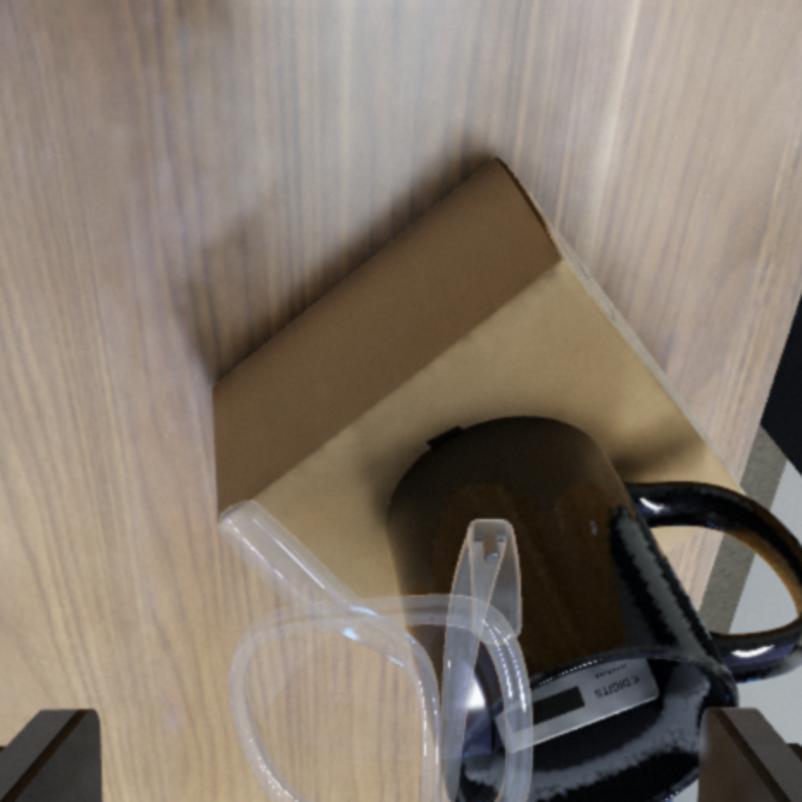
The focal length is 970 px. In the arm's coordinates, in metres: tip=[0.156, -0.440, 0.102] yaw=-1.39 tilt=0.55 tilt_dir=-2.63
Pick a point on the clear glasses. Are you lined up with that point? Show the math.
Clear glasses: at (428, 749)
Spot straight below the gripper: (399, 728)
Gap right in the image ≈ 0.004 m
Gap up in the image ≈ -0.005 m
Image right, in the arm's axes = (cos(yaw), sin(yaw)) = (cos(-1.39), sin(-1.39)) = (0.180, -0.984)
Image up, in the arm's axes = (-sin(yaw), cos(yaw)) = (0.984, 0.180)
Move = gap right × image right + gap up × image up = 0.004 × (0.180, -0.984) + (-0.005) × (0.984, 0.180) = (-0.004, -0.005) m
Goal = tip + move = (0.156, -0.440) + (-0.004, -0.005) = (0.152, -0.445) m
Length of the move = √((-0.004)² + (-0.005)²) = 0.006 m
Lined up (within 0.02 m)? 0.006 < 0.02, so yes
